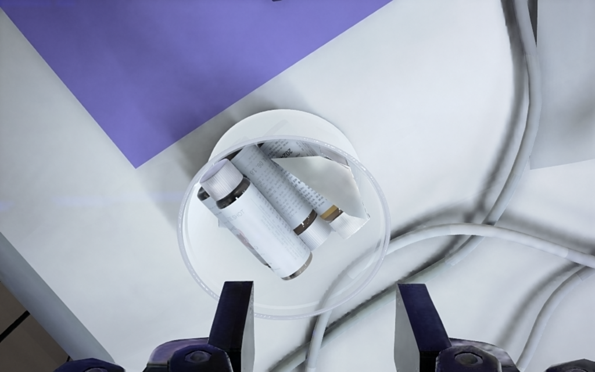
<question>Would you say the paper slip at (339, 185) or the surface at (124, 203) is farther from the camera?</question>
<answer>the surface at (124, 203)</answer>
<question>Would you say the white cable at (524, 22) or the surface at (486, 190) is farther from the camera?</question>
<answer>the surface at (486, 190)</answer>
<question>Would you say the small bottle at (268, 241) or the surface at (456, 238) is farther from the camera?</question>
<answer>the surface at (456, 238)</answer>
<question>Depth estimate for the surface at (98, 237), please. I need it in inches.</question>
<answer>Around 18.5 in.</answer>
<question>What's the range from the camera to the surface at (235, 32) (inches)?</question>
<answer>Roughly 16.2 in from the viewpoint.</answer>
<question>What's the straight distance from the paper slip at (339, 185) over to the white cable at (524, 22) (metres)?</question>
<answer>It comes to 0.140 m.</answer>
